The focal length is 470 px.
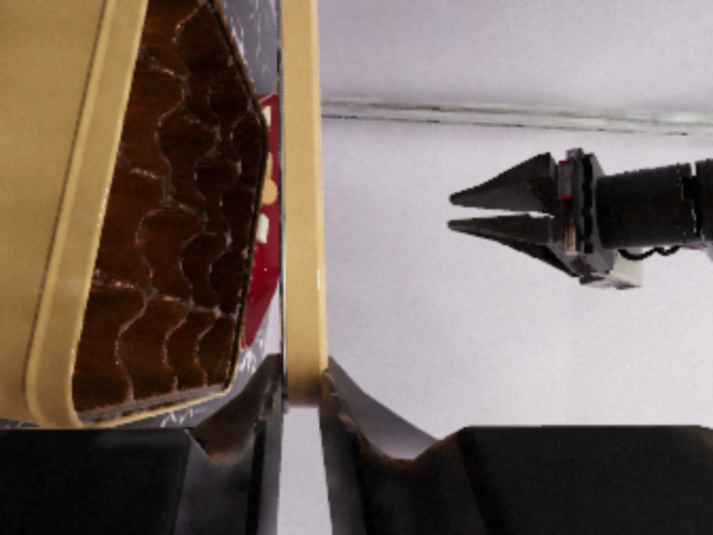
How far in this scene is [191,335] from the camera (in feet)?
0.816

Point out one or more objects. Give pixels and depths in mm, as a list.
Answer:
- tin lid (297, 246): 130 mm

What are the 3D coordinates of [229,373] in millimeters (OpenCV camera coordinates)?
(-84, 68, 295)

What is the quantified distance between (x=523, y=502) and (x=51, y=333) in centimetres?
12.9

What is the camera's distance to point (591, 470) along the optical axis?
3.8 cm

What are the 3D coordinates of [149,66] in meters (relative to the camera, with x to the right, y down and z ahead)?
(-0.079, -0.077, 0.169)

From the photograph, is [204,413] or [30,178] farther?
[204,413]

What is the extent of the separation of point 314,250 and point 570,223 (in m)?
0.281

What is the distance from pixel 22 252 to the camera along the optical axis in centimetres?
12.5

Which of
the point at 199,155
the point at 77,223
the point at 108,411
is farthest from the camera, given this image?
the point at 199,155

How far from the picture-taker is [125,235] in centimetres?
17.1

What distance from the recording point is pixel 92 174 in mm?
129

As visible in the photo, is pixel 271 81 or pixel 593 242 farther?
pixel 271 81

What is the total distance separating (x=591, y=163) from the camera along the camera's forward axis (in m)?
0.368

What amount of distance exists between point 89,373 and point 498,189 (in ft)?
1.072

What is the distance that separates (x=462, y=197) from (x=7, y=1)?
0.336 meters

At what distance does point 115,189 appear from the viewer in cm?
17.3

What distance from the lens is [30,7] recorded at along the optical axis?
140mm
